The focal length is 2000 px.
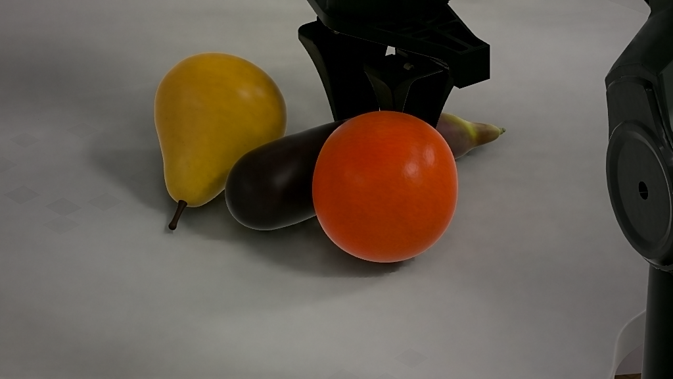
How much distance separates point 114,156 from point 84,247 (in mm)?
97

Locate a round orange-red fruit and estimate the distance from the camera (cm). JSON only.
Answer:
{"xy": [392, 168], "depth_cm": 99.8}

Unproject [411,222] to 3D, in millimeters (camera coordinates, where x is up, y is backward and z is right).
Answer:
(-16, -1002, 37)

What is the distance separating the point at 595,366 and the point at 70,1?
1.660 feet

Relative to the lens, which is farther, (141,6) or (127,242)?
(141,6)

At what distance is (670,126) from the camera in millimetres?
705

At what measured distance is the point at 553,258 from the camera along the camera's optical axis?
1.047 m

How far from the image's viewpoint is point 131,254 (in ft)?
3.441

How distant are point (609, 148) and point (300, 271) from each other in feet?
1.055

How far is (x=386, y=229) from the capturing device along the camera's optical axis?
1.002 m

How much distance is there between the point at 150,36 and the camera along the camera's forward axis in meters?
1.270

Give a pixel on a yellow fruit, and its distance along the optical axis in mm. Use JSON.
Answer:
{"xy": [246, 104], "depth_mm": 1074}

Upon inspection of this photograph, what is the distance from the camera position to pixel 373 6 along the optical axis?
103.8cm

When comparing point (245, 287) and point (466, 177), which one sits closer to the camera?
point (245, 287)

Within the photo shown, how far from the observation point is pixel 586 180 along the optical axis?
43.94 inches

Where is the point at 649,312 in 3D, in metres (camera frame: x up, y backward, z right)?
(-0.048, -0.771, 0.121)

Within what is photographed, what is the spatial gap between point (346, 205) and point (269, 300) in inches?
2.46

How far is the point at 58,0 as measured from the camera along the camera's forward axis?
51.79 inches

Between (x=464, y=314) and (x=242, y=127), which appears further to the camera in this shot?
(x=242, y=127)
